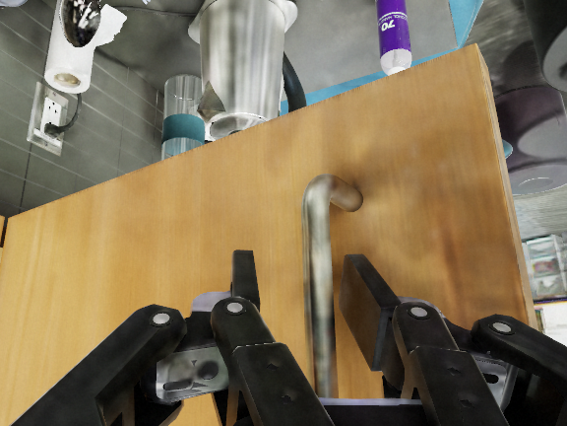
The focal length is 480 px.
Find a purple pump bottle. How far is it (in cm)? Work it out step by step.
Location: (395, 14)
Opposite edges: (378, 37), (409, 35)
Apparent span = sqrt((409 - 378)**2 + (37 - 35)**2) = 31 px
Real span ~ 4.7 cm
Depth = focal length * real span / apparent span = 480 * 4.7 / 31 = 72.8 cm
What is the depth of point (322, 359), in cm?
14.2
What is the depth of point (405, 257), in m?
0.169
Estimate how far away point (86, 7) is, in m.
0.621
